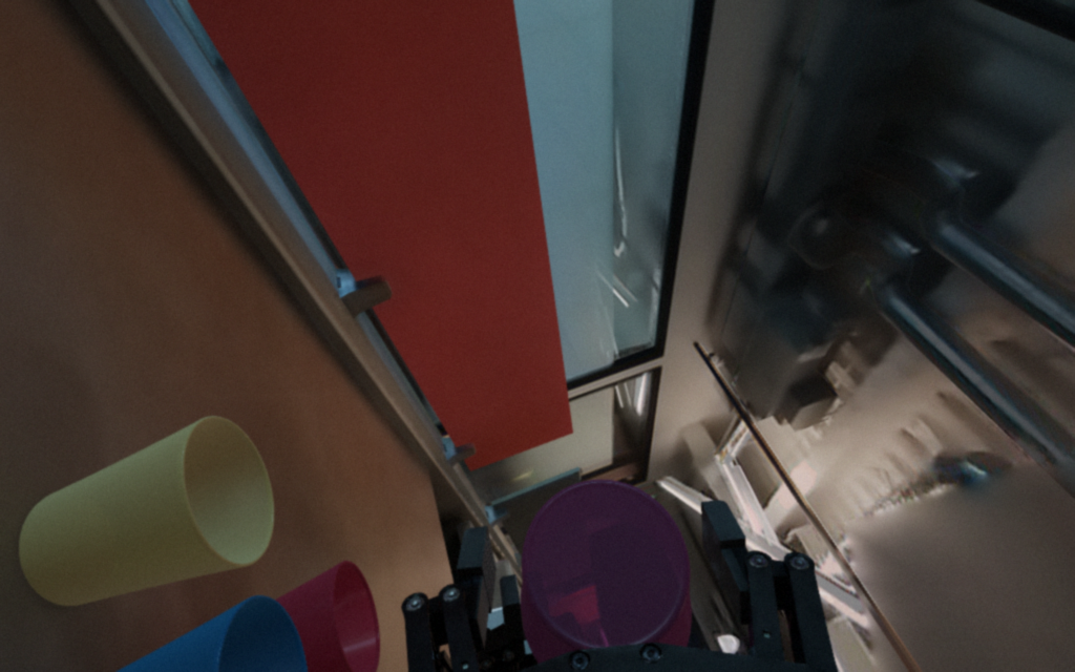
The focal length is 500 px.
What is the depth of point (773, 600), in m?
0.126
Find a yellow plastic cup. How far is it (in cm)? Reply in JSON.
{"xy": [198, 484], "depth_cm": 28.8}
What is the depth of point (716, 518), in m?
0.156
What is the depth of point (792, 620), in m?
0.132
